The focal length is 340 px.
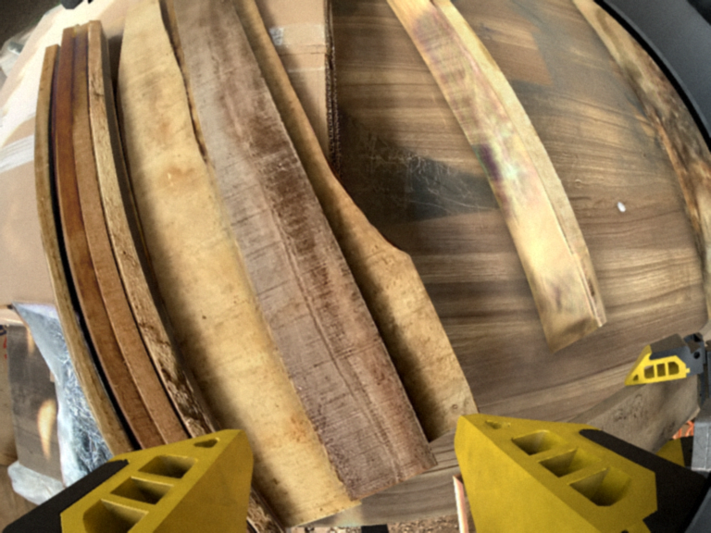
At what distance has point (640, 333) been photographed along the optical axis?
0.377m

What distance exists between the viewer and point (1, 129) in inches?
11.47

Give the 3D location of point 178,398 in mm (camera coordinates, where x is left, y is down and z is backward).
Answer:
(128, 95, -206)

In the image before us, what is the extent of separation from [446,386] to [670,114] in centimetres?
69.3

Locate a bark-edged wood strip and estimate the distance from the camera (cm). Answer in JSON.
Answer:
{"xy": [170, 355], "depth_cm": 21.4}

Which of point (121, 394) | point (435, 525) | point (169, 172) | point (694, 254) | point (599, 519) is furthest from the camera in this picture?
point (435, 525)

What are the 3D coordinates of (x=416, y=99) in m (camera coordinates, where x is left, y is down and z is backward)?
(-0.085, -0.235, -0.427)

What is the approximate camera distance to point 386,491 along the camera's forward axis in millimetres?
329

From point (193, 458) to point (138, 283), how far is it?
20.7 cm

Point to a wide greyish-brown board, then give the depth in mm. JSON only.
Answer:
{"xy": [338, 407], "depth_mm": 220}

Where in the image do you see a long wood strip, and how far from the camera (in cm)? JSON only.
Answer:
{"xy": [526, 215], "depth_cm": 34.8}

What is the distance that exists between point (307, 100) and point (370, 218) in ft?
0.503

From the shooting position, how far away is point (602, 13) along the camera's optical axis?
464 mm

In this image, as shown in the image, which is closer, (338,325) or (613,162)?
(338,325)

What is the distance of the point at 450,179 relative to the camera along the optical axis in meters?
0.405

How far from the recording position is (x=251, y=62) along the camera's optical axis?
0.879ft

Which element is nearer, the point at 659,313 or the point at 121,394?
the point at 121,394

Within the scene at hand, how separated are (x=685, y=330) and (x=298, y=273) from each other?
651mm

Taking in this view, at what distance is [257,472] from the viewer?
22.3cm

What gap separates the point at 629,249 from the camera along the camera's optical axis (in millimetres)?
402
